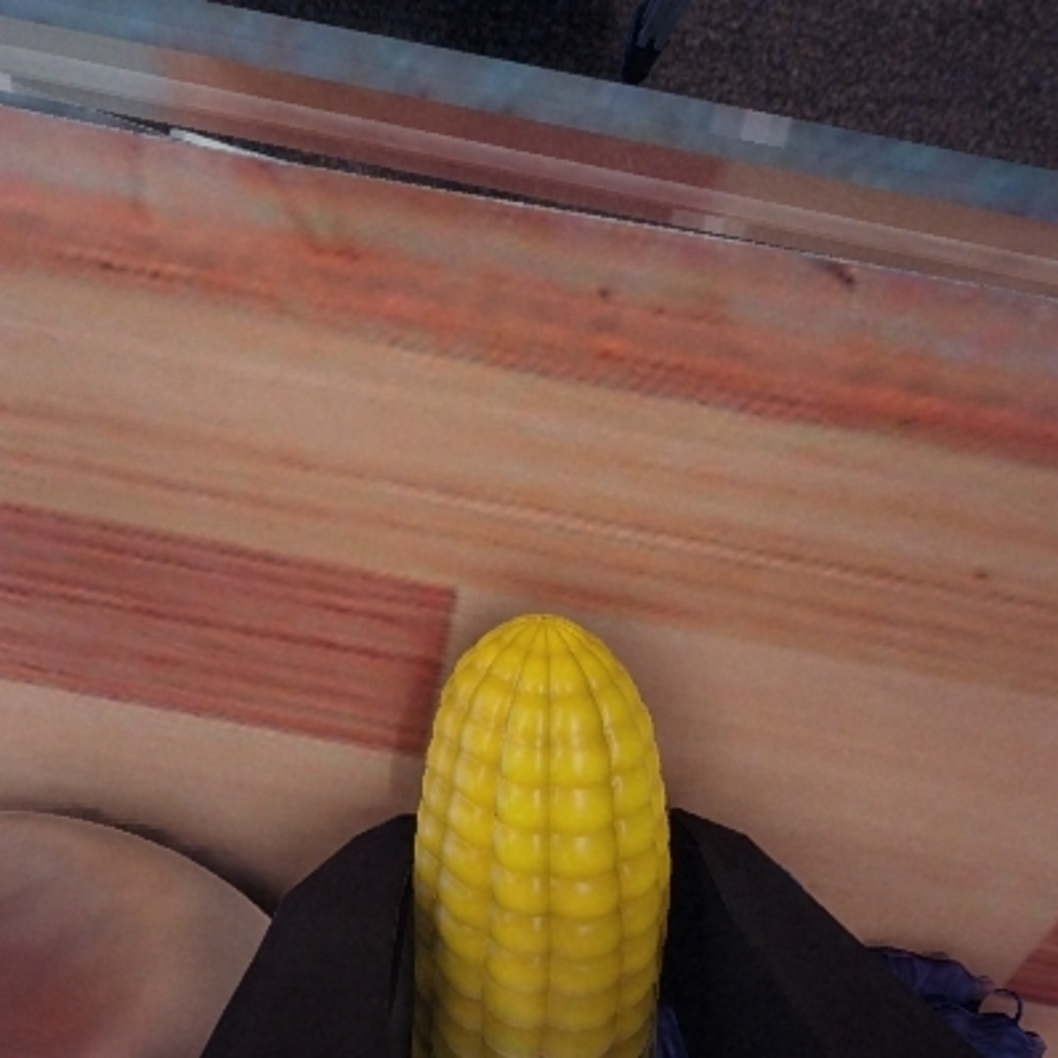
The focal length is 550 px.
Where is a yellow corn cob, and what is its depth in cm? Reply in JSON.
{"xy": [522, 939], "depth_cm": 5.6}
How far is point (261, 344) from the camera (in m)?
0.066
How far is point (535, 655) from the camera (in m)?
0.059
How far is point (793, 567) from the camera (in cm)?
7.2
